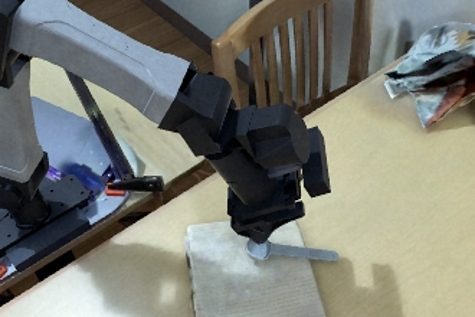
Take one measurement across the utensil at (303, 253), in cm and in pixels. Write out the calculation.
Physical size ≈ 14.7 cm
Edge pixels: (246, 249), (339, 257)
Size in pixels = √((339 - 246)² + (257 - 249)²) = 93 px
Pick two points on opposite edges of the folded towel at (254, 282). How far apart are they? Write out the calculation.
Physical size ≈ 18.9 cm
Edge pixels: (191, 294), (313, 272)
Size in pixels = √((313 - 191)² + (294 - 272)²) = 124 px
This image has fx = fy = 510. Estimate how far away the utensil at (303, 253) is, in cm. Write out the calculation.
Depth = focal length × physical size / size in pixels = 510 × 14.7 / 93 = 80.6 cm
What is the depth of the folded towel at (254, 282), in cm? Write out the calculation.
Depth = focal length × physical size / size in pixels = 510 × 18.9 / 124 = 77.7 cm
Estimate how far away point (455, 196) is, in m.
0.869
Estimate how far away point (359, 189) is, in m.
0.889
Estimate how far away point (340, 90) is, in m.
1.395
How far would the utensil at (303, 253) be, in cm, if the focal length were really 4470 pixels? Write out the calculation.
Depth = focal length × physical size / size in pixels = 4470 × 14.7 / 93 = 706.5 cm
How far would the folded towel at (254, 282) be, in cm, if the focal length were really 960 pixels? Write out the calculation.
Depth = focal length × physical size / size in pixels = 960 × 18.9 / 124 = 146.3 cm
